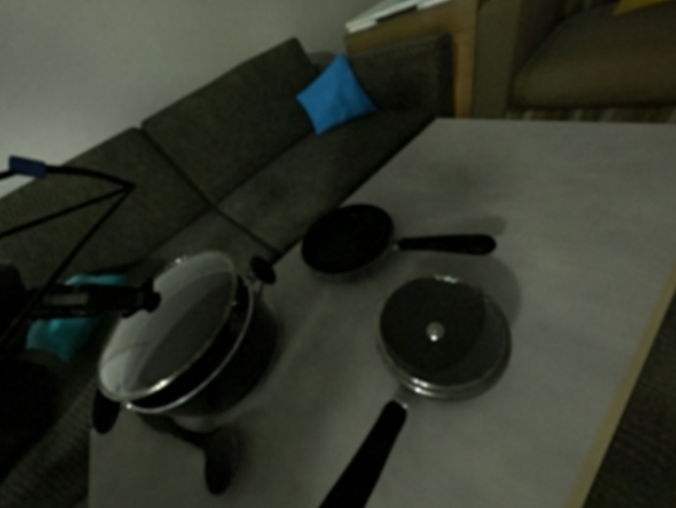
How much distance separates the camera from the black serving spoon seen at (224, 452) in inches? Answer in a sentence.
=> The camera's distance to the black serving spoon seen at (224, 452) comes out to 13.3 in.
How much distance separates the camera from the black frying pan seen at (357, 252) in inches? Answer in a sentence.
=> The camera's distance to the black frying pan seen at (357, 252) comes out to 19.9 in.
How much distance separates the camera from the spot at pixel (113, 221) in inches? Answer in a sentence.
=> The camera's distance to the spot at pixel (113, 221) comes out to 33.0 in.
How much distance separates the camera from the spot at pixel (594, 219) in inches? Answer in a sentence.
=> The camera's distance to the spot at pixel (594, 219) comes out to 15.2 in.
How much distance separates the camera from the small glass lid seen at (426, 353) in inches? Answer in a sentence.
=> The camera's distance to the small glass lid seen at (426, 353) comes out to 10.9 in.
How much distance separates the camera from the blue cushion seen at (338, 97) in inches? Answer in a sentence.
=> The camera's distance to the blue cushion seen at (338, 97) comes out to 40.2 in.
Estimate depth: the clear glass lid seen at (190, 293). (Unit: inches) Answer in a sentence.
=> From where the picture was taken, the clear glass lid seen at (190, 293) is about 13.1 in away.
What is the depth value of the spot at pixel (72, 199) in inches? Answer in a sentence.
=> The distance between the lens and the spot at pixel (72, 199) is 30.7 in.
